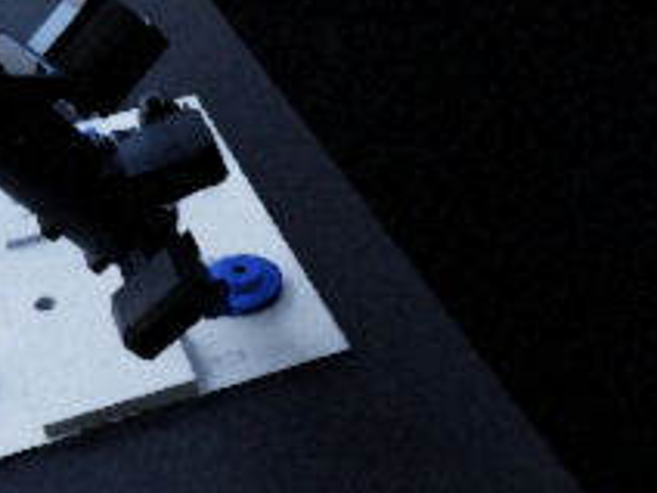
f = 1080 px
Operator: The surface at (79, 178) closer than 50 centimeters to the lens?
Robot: no
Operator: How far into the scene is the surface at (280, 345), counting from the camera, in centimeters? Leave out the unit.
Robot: 77.5
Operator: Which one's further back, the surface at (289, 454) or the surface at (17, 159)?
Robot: surface at (289, 454)
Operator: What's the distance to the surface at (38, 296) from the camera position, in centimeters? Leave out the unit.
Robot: 80.4
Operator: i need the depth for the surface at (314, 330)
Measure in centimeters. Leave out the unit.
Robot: 78.6
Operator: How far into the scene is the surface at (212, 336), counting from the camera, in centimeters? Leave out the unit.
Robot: 78.4
